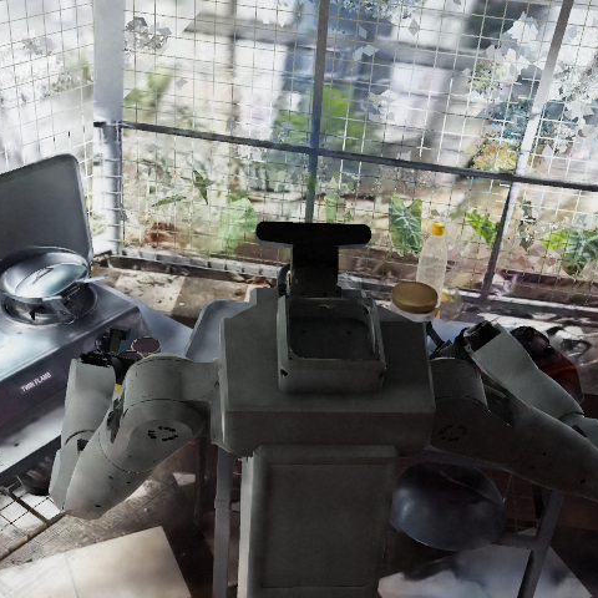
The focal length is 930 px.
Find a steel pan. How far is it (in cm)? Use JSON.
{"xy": [16, 269], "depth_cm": 248.4}
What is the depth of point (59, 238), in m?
2.683
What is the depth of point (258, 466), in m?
1.158
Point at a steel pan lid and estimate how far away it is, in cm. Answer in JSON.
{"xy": [41, 279], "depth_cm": 239.9}
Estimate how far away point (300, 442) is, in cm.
115.5
